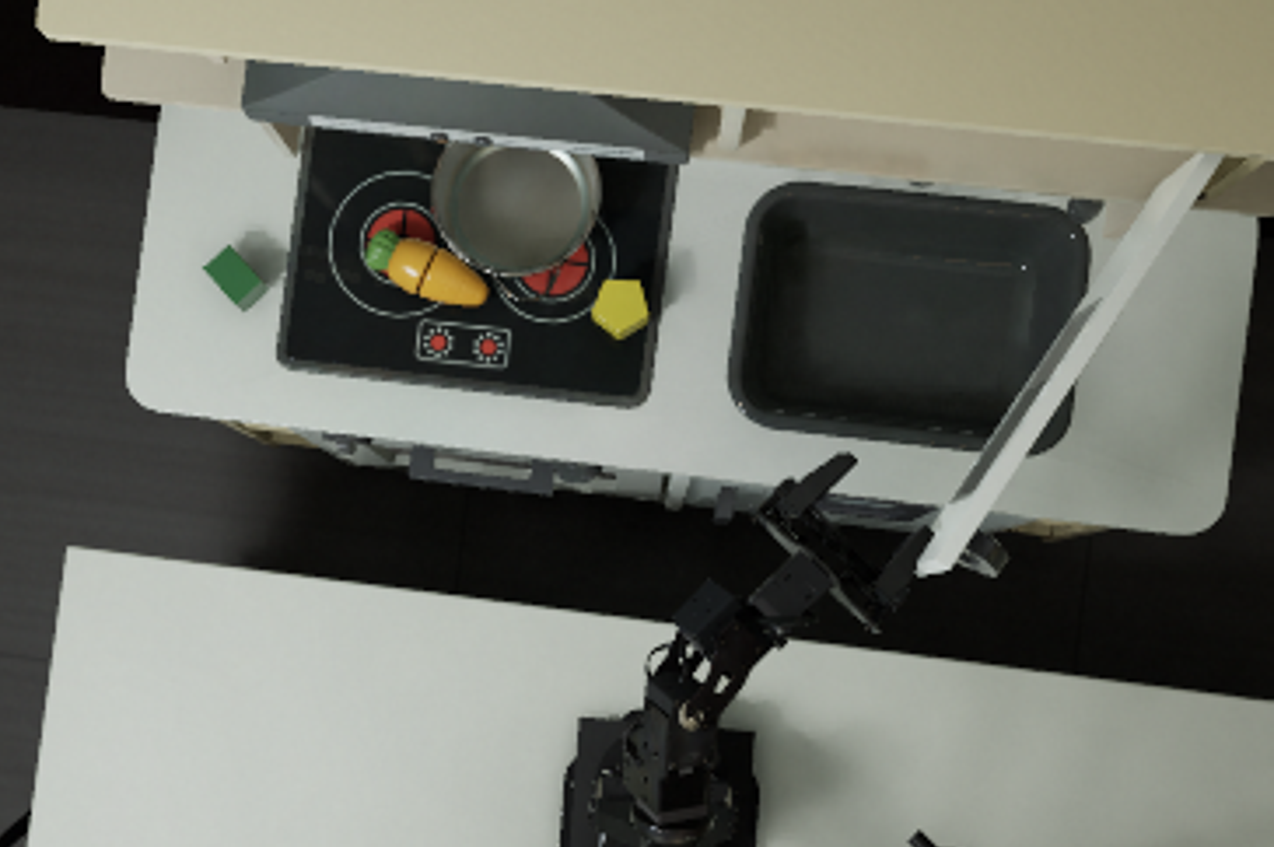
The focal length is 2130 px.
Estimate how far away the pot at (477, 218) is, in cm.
157.7
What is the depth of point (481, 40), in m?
1.171
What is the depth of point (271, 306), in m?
1.586
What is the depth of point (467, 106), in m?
1.275
